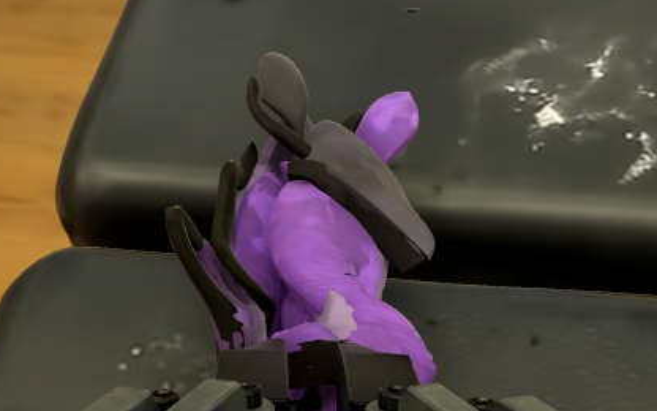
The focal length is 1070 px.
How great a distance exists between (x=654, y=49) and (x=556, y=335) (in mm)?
152

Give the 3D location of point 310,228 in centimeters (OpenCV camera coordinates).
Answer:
(-0.4, 0.6, 26.2)

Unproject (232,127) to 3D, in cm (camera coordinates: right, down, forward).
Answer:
(-3.2, -2.7, 36.1)

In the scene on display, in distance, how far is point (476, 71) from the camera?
0.385 m

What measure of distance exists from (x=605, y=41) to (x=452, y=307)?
150 mm

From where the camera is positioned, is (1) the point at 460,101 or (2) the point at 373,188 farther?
(1) the point at 460,101

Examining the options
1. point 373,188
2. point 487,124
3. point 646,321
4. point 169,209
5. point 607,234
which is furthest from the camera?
point 487,124

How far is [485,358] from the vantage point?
28.9 centimetres

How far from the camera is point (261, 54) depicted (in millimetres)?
392

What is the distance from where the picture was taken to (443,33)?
1.318ft

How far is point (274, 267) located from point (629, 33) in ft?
0.685

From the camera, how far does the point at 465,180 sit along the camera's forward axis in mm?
346

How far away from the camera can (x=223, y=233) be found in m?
0.252

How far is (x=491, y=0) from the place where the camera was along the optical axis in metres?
0.420

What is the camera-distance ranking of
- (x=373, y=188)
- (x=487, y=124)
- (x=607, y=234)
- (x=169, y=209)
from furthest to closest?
(x=487, y=124)
(x=607, y=234)
(x=373, y=188)
(x=169, y=209)

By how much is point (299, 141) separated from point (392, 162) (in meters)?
0.068

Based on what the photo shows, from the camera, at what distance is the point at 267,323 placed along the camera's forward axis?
0.792 feet

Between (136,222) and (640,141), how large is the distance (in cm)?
16.8

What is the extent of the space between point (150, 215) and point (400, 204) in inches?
4.10

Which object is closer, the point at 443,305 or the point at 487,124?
the point at 443,305

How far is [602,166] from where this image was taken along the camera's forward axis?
0.350m

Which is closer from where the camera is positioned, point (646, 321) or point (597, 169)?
point (646, 321)

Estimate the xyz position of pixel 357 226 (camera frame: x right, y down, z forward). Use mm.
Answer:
(7, 5, 269)
